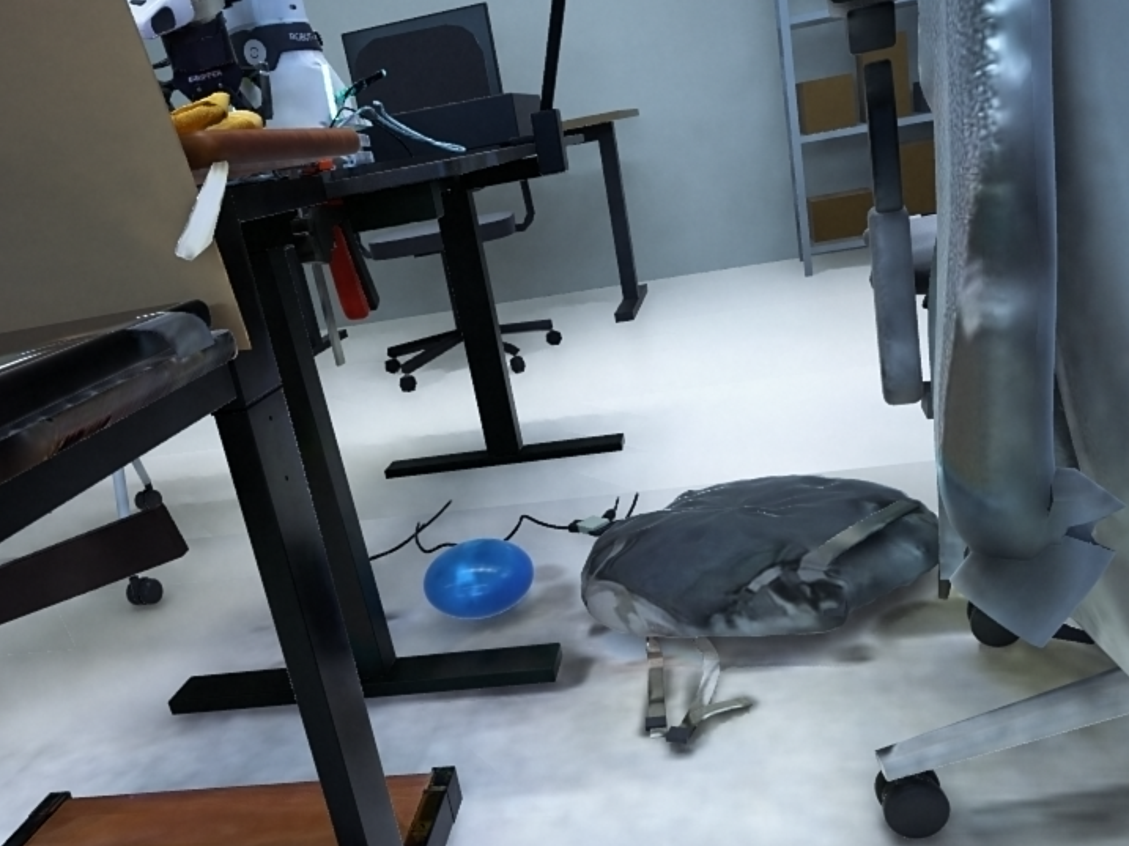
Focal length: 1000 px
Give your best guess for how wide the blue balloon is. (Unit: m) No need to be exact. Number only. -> 0.2
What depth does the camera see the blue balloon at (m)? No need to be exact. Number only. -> 1.5
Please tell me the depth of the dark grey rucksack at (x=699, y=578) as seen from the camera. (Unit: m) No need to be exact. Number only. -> 1.3
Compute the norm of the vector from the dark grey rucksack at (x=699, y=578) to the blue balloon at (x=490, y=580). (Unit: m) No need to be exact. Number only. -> 0.3
